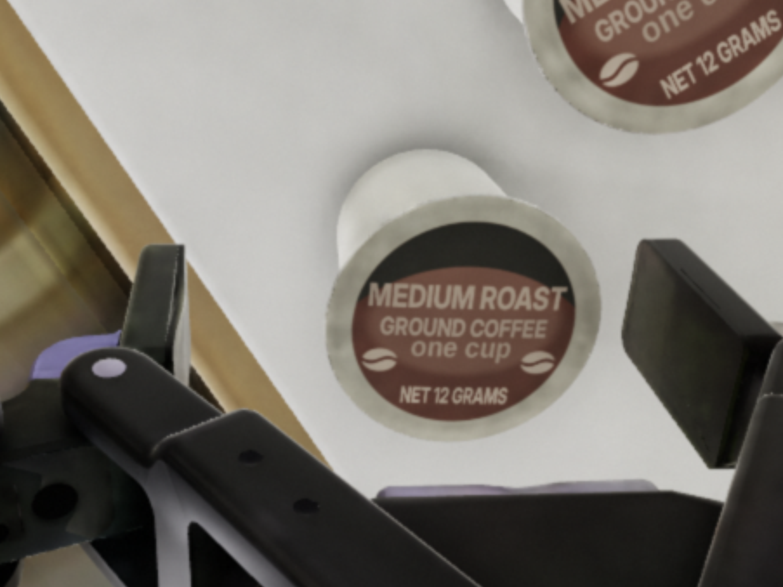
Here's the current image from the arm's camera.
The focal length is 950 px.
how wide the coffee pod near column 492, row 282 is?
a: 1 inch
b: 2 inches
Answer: b
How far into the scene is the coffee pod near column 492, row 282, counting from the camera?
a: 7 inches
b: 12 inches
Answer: a
